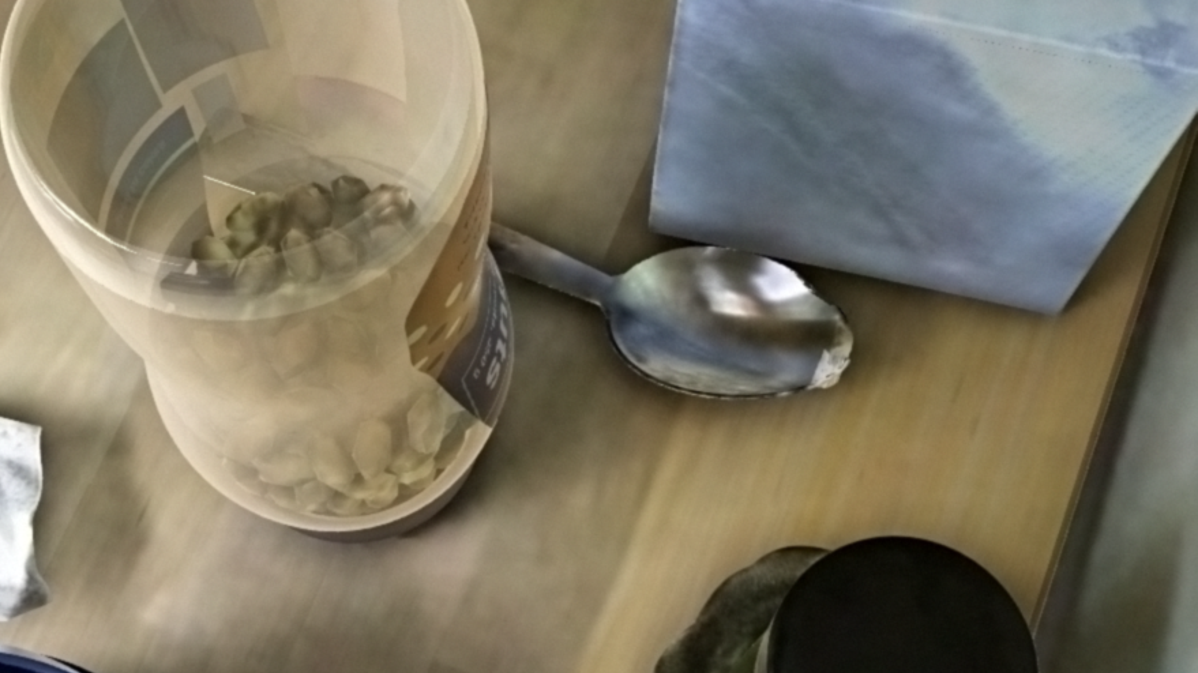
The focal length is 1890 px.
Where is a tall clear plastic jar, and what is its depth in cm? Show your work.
Position in the image: (206, 115)
Edges: (97, 307), (482, 68)
Apparent span = sqrt((482 - 97)^2 + (307 - 68)^2) = 453 px
True span ≈ 7.5 cm
Distance = focal length * true span / apparent span = 1890 * 7.5 / 453 = 31.3 cm
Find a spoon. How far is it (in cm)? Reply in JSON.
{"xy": [738, 323], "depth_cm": 48.9}
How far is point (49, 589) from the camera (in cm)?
47.6
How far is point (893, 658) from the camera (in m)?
0.34
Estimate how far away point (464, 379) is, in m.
0.39
